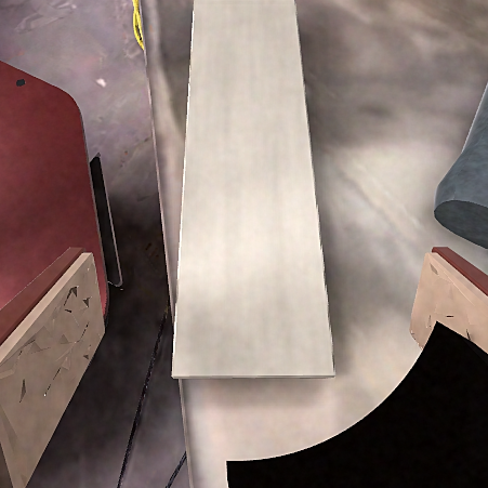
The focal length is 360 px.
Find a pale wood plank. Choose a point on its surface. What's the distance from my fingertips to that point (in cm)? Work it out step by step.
Where the fingertips would meet: pixel (258, 293), depth ≈ 8.7 cm
Pale wood plank: pixel (260, 210), depth ≈ 11.9 cm
Forward = object depth − fingertip depth = 11.9 − 8.7 = 3.2 cm
Right of the fingertips ≈ 0.3 cm
Down from the fingertips ≈ -2.1 cm
Straight-line distance = √(forward² + right² + down²) = √(3.2² + 0.3² + (-2.1)²) = 3.8 cm
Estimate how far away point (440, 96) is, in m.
0.155
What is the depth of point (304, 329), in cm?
10.4
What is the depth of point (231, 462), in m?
0.015
